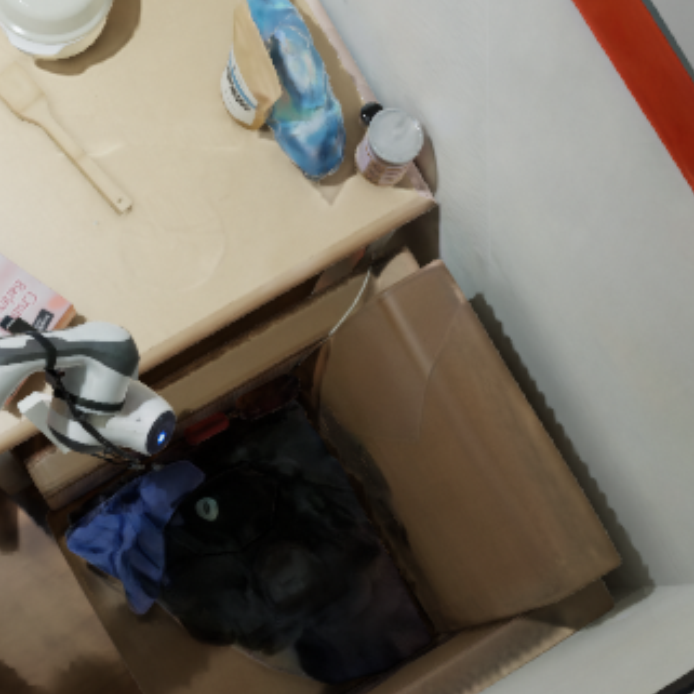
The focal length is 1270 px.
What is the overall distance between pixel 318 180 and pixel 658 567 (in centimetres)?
86.8

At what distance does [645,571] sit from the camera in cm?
222.9

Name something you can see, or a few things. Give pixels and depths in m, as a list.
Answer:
- black clothes (359,602): 2.310 m

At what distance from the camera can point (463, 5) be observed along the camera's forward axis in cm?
181.2

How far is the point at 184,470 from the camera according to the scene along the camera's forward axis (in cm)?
221.9

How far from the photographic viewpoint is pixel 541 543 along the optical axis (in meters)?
2.05

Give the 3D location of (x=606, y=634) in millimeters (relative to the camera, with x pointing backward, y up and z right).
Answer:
(-2051, -468, 422)

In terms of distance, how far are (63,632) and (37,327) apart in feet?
3.21

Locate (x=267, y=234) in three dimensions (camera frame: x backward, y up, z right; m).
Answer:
(-2.142, 0.181, -0.134)

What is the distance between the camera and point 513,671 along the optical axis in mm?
2147

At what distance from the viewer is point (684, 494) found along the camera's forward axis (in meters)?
1.94

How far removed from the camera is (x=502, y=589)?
214.5cm

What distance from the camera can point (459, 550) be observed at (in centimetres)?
219.1

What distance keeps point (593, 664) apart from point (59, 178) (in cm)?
114.6
